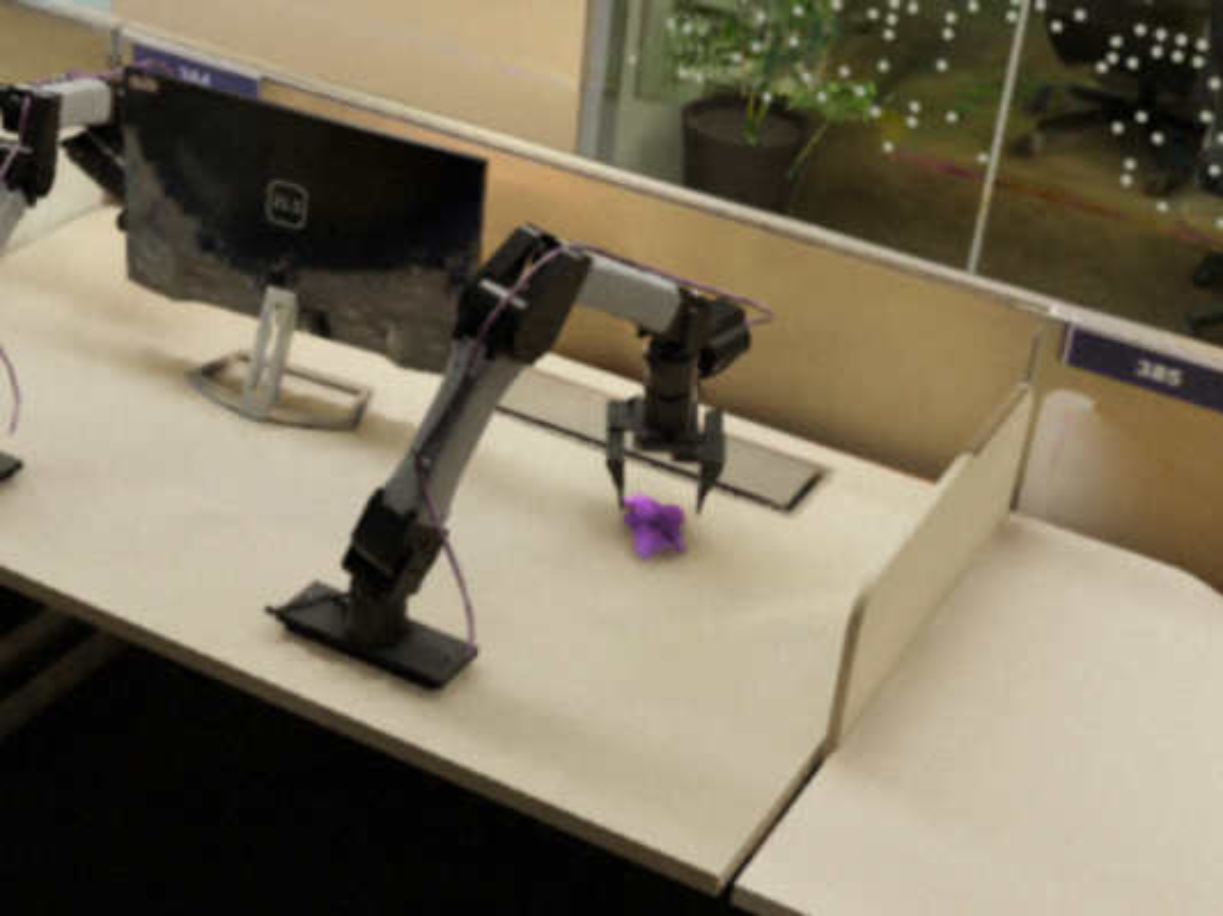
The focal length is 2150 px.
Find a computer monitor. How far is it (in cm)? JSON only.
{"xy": [271, 205], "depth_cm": 259.7}
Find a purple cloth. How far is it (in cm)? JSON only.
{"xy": [645, 526], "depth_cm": 250.3}
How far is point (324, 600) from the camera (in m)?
2.264
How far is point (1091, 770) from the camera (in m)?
2.208
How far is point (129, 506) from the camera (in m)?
2.474
